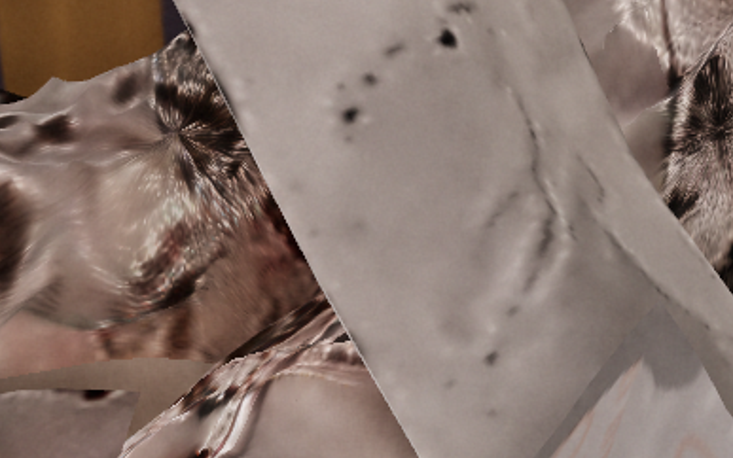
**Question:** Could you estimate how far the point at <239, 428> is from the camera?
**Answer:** 33.9 centimetres

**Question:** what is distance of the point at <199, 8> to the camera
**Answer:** 35.6 centimetres

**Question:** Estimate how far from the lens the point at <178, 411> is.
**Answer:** 35.2 centimetres

